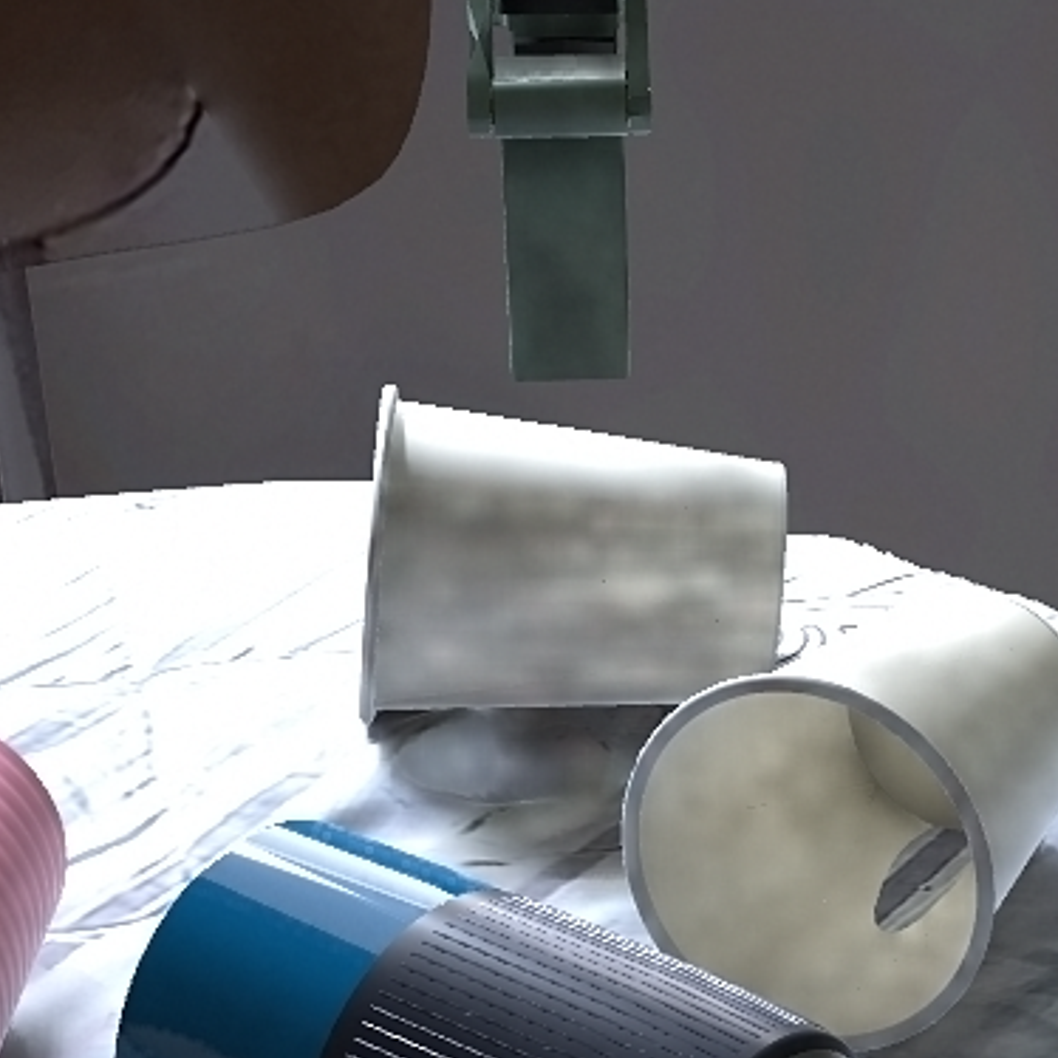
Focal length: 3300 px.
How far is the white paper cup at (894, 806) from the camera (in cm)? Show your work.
Real size ≈ 6.7 cm
Edges: (693, 698), (1017, 873)
Apparent size = √((1017 - 693)² + (873 - 698)²) = 368 px
Distance from the camera = focal length × real size / apparent size = 3300 × 6.7 / 368 = 60.1 cm
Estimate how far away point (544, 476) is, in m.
0.678
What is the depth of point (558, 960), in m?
0.504
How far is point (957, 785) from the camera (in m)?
0.567
